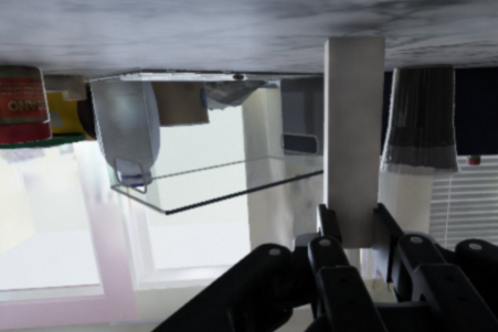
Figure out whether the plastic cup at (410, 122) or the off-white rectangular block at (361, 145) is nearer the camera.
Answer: The off-white rectangular block.
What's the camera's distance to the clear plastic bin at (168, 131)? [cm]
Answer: Approx. 29.8 cm.
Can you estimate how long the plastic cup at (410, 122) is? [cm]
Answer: Approx. 12.1 cm.
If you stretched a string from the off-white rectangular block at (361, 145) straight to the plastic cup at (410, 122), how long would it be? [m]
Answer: Approx. 0.261 m.
